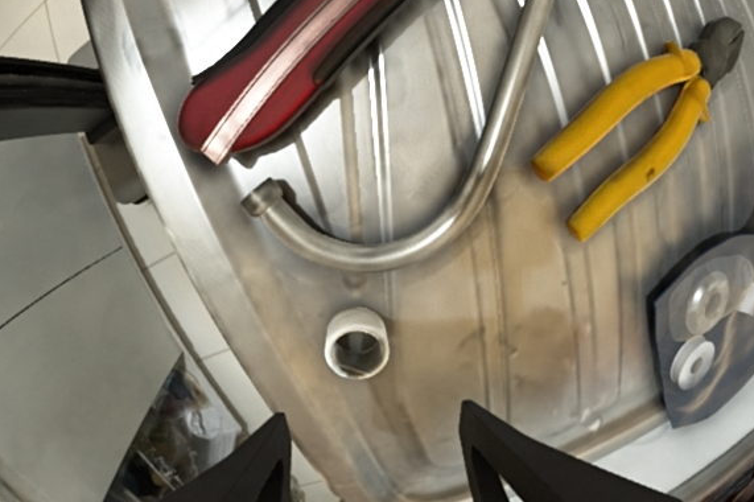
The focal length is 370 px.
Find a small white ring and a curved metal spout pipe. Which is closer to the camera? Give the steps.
Small white ring: at (373, 363), depth ~ 17.7 cm
Curved metal spout pipe: at (483, 169), depth ~ 14.5 cm
Compare the depths: 14.5 < 17.7
Closer: curved metal spout pipe
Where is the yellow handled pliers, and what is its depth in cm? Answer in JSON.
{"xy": [708, 50], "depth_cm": 11.6}
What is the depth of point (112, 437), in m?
0.64
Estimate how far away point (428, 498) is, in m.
0.25
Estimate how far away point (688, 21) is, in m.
0.12
